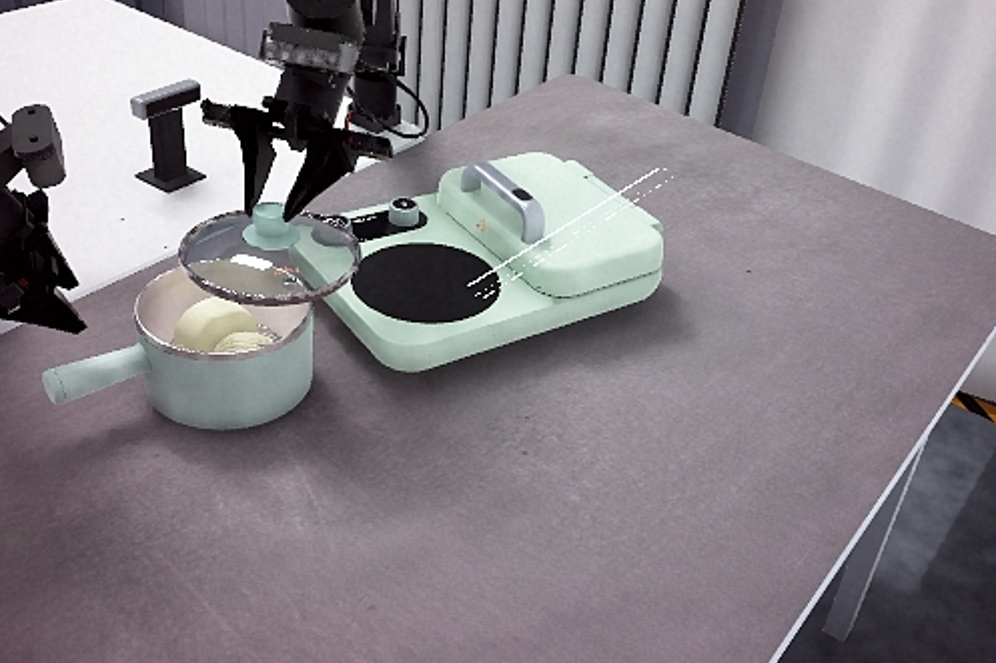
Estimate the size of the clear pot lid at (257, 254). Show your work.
Physical size ≈ 15.7 cm
Edge pixels: (178, 254), (362, 254)
Size in the image = 362 - 178 = 184 px
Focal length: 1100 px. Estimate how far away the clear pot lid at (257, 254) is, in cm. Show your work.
Distance from the camera = focal length · physical size / size in the image = 1100 · 15.7 / 184 = 93.9 cm
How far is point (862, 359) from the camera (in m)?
1.241
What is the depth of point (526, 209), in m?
1.154
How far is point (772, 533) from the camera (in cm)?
99.2
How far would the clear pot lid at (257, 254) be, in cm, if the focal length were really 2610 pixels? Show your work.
Distance from the camera = focal length · physical size / size in the image = 2610 · 15.7 / 184 = 222.7 cm
